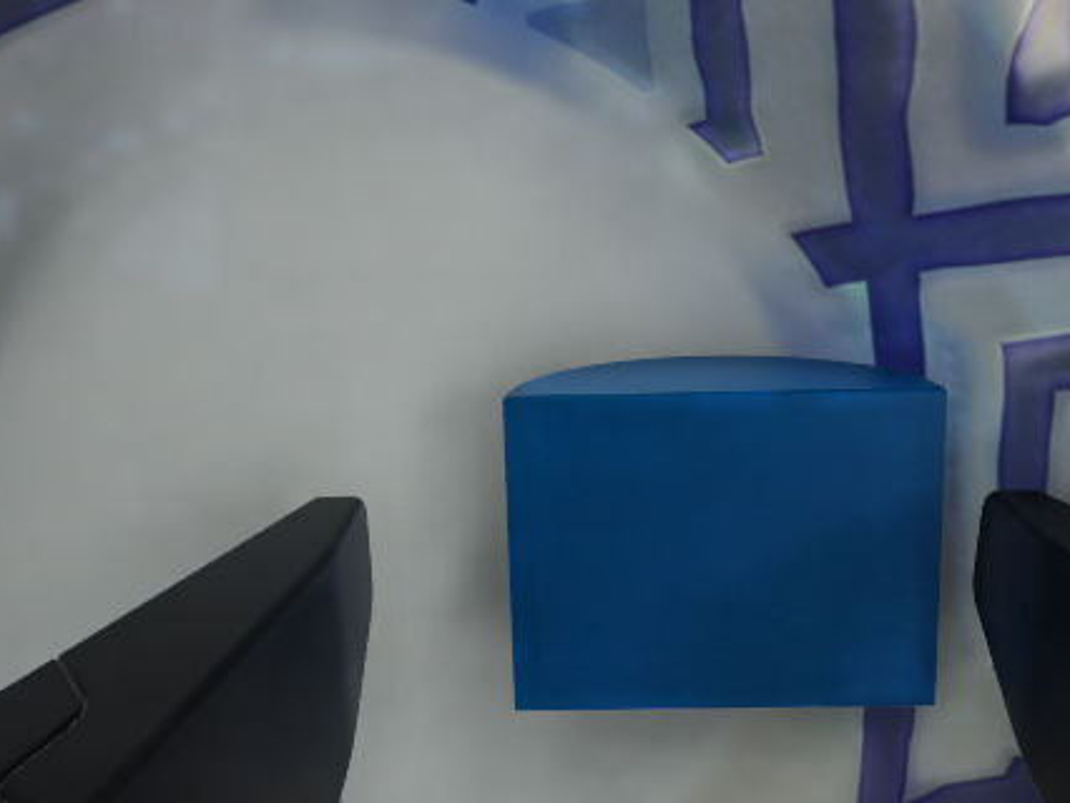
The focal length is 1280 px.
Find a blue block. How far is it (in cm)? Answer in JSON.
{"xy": [837, 473], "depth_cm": 11.1}
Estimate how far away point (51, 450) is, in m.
0.121
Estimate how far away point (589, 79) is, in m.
0.115
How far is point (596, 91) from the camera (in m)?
0.116
